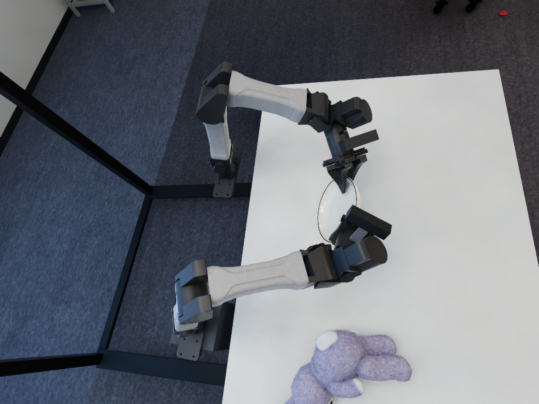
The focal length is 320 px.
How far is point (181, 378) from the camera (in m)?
1.540
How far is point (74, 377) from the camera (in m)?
1.758
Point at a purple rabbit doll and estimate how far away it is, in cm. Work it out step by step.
Pixel: (321, 383)
Opposite edges: (302, 366), (410, 366)
Size in pixels = 410 - 302 = 108 px
True size ~ 24.7 cm
Distance from the camera = focal length * true size / size in pixels = 320 * 24.7 / 108 = 73.2 cm
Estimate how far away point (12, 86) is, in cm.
115.6
